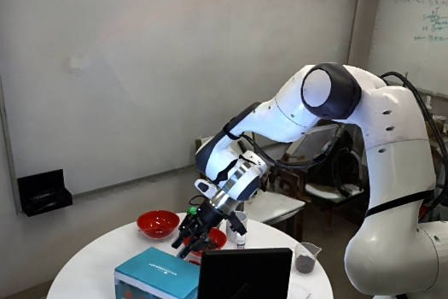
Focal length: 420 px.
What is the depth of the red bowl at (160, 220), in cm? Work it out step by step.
True span: about 15.4 cm
Opposite edges: (137, 224), (178, 224)
Span in the image = 178 - 137 = 41 px
Distance = focal length * true span / span in the image = 420 * 15.4 / 41 = 157.8 cm
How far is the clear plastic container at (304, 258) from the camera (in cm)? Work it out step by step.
True span: about 10.7 cm
Opposite edges: (296, 270), (307, 242)
Span in the image = sqrt((307 - 296)^2 + (270 - 242)^2) = 30 px
Distance = focal length * true span / span in the image = 420 * 10.7 / 30 = 149.8 cm
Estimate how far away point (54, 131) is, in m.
2.026
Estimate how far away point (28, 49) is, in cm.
183.4
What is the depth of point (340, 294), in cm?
252.5
